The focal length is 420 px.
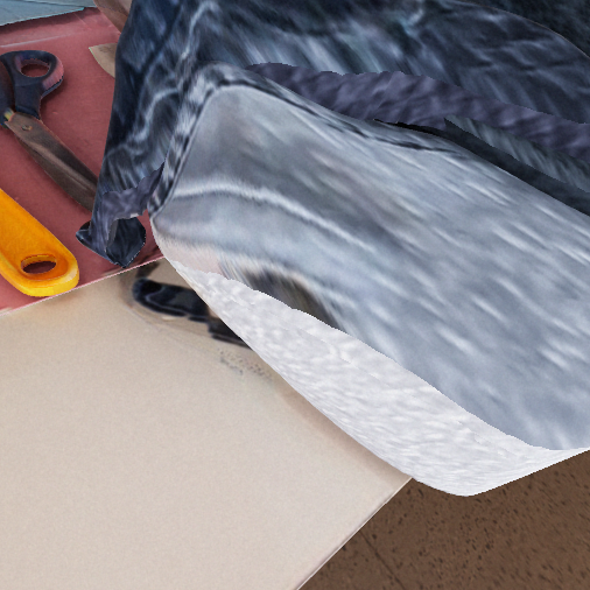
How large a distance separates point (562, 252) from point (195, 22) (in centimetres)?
16.5

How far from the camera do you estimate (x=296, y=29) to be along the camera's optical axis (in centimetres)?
15.6

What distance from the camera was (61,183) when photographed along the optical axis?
0.286 meters

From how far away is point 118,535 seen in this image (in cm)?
18.5

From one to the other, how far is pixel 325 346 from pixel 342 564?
0.902 m

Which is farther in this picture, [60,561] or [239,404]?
[239,404]

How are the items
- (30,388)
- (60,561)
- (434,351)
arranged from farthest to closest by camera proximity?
(30,388), (60,561), (434,351)

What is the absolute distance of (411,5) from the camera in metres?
0.157

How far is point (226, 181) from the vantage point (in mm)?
155

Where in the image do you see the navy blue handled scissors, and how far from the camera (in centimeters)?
(19, 112), 31.6 centimeters

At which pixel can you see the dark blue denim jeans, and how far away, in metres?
(480,39), 0.152 metres

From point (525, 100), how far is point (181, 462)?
21.4cm

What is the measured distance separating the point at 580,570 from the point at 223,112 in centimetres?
129.8

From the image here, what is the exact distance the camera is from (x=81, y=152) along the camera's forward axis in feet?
1.051

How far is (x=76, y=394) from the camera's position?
0.709ft

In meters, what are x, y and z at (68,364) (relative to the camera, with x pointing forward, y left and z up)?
(0.224, 0.119, -0.036)

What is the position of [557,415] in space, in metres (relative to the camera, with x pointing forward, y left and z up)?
(0.140, -0.088, -0.040)

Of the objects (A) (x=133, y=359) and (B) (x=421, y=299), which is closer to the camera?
(B) (x=421, y=299)

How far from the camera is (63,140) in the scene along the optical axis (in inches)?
12.73
